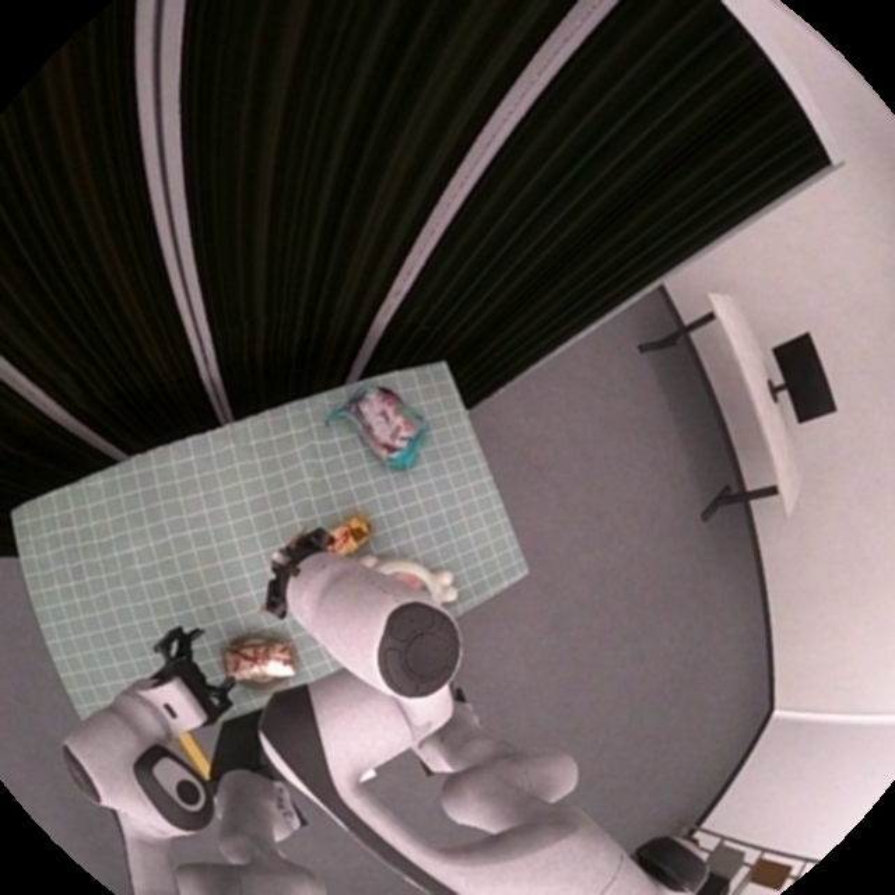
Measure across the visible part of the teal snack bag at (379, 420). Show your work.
Real span ≈ 20.1 cm
Opposite edges: (345, 401), (419, 444)
Span in pixels = √((419 - 345)² + (444 - 401)²) = 86 px
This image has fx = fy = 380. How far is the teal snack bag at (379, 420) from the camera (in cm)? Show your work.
Depth = focal length · real span / span in pixels = 380 · 20.1 / 86 = 88.8 cm
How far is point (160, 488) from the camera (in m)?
0.65
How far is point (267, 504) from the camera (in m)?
0.75
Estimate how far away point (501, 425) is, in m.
1.89
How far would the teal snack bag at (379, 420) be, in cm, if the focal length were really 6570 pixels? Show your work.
Depth = focal length · real span / span in pixels = 6570 · 20.1 / 86 = 1535.5 cm
